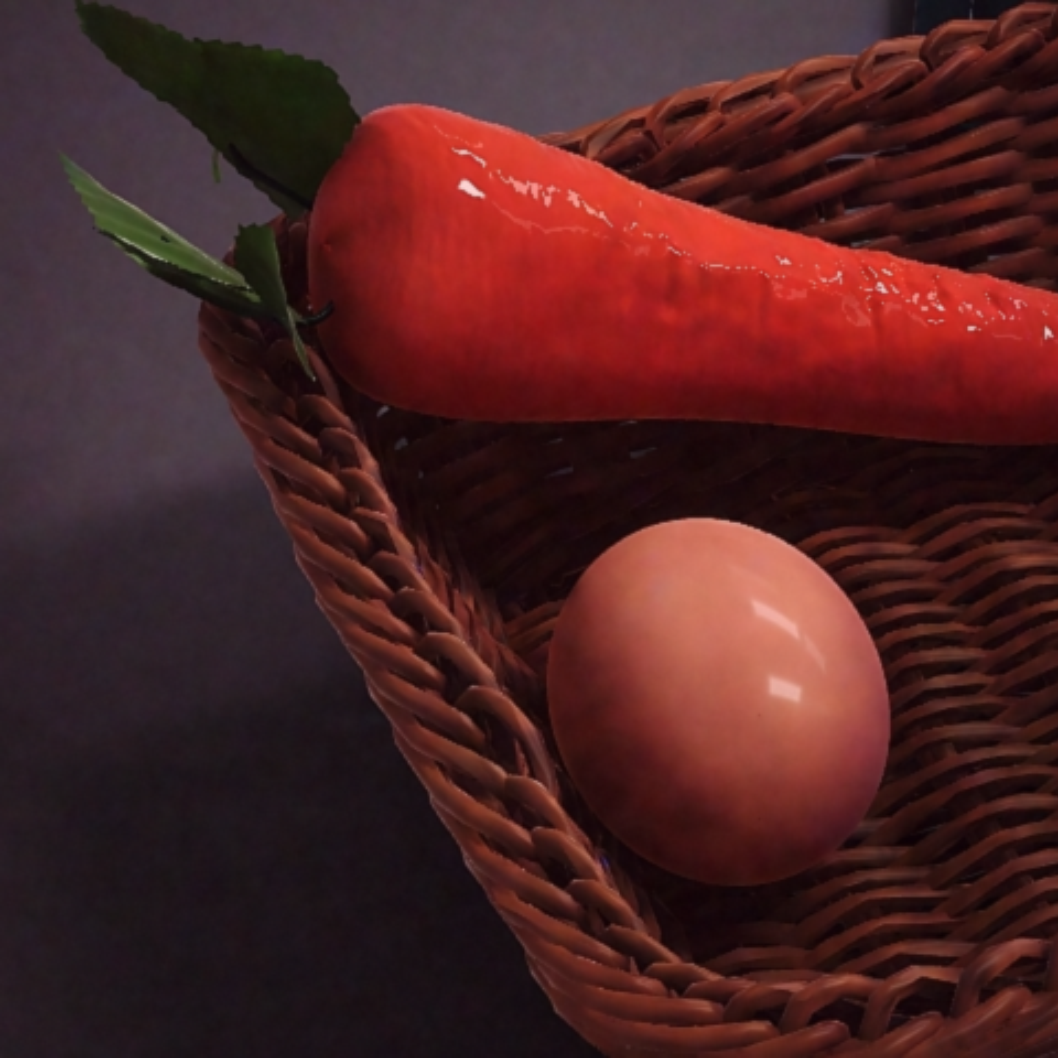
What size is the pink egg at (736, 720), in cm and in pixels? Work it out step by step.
True size: about 5.0 cm
Edge pixels: (586, 570), (850, 835)
Size in pixels = sqrt((850 - 586)^2 + (835 - 570)^2) = 374 px
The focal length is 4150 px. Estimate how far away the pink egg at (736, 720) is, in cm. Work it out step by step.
Depth = focal length * true size / size in pixels = 4150 * 5.0 / 374 = 55.5 cm
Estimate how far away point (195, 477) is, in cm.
64.5
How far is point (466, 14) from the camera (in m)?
0.751
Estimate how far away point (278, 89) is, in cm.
56.4
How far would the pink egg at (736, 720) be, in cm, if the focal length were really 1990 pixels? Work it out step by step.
Depth = focal length * true size / size in pixels = 1990 * 5.0 / 374 = 26.6 cm
